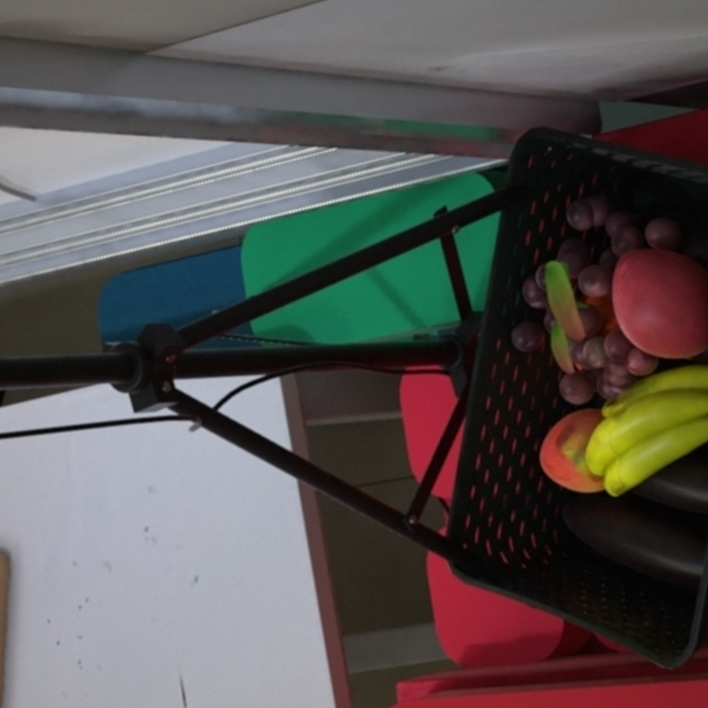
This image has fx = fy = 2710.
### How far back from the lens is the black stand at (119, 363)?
2.0m

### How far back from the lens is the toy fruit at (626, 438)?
2.2m

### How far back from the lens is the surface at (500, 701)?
2.2m

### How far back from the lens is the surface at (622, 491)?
2.2m

